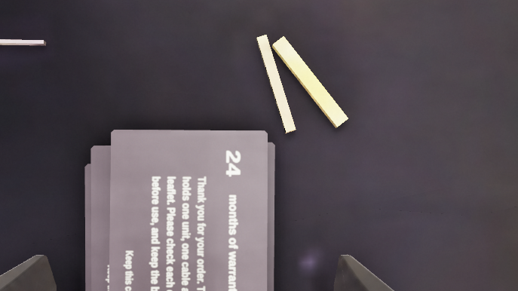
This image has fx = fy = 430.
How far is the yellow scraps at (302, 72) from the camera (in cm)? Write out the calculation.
Actual size ~ 3.8 cm
Edge pixels: (277, 41), (342, 123)
Apparent size = sqrt((342 - 277)**2 + (123 - 41)**2) = 105 px
Depth = focal length * actual size / apparent size = 430 * 3.8 / 105 = 15.6 cm
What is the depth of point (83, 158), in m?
0.158
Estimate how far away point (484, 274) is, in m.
0.158
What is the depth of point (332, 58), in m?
0.160
